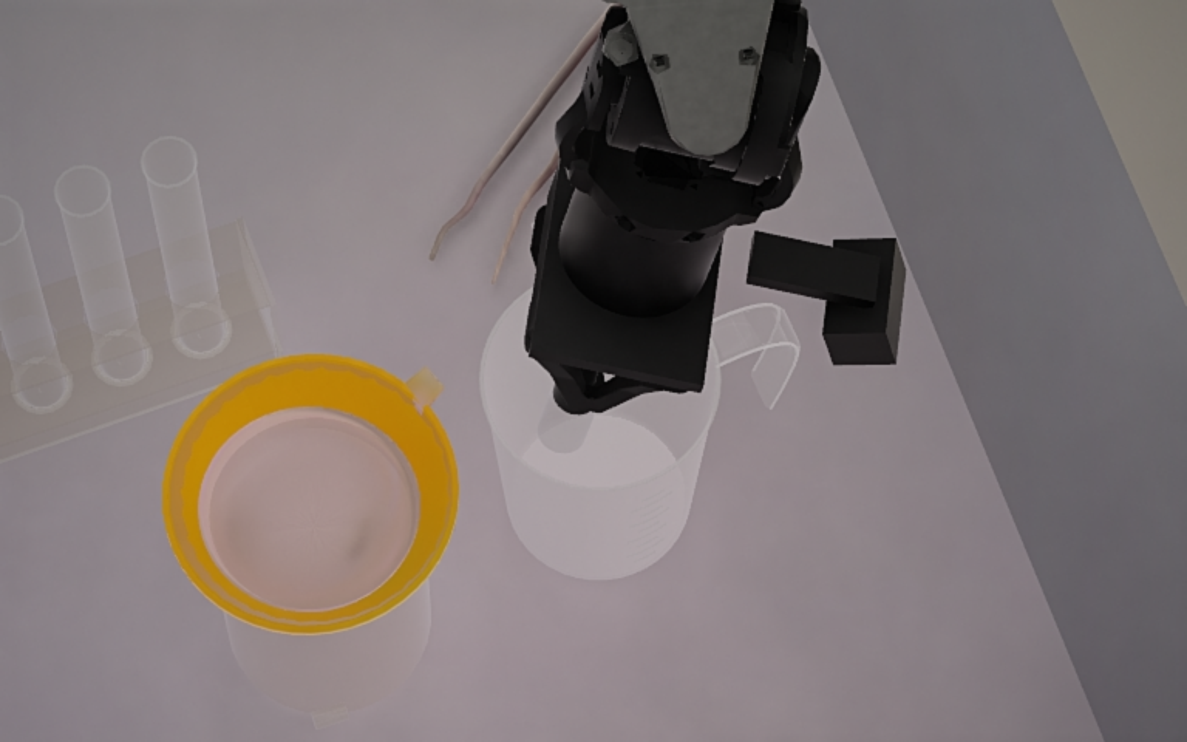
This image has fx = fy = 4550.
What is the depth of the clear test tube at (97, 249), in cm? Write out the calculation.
Actual size: about 2.0 cm
Edges: (71, 255), (120, 245)
Size in pixels = sqrt((120 - 71)^2 + (255 - 245)^2) = 50 px
Distance from the camera = focal length * actual size / size in pixels = 4550 * 2.0 / 50 = 182.0 cm
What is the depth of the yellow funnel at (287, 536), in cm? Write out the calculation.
Actual size: about 10.7 cm
Edges: (164, 520), (441, 557)
Size in pixels = sqrt((441 - 164)^2 + (557 - 520)^2) = 279 px
Distance from the camera = focal length * actual size / size in pixels = 4550 * 10.7 / 279 = 174.5 cm
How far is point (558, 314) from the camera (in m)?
1.67
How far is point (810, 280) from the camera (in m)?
1.68
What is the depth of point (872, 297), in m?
1.68
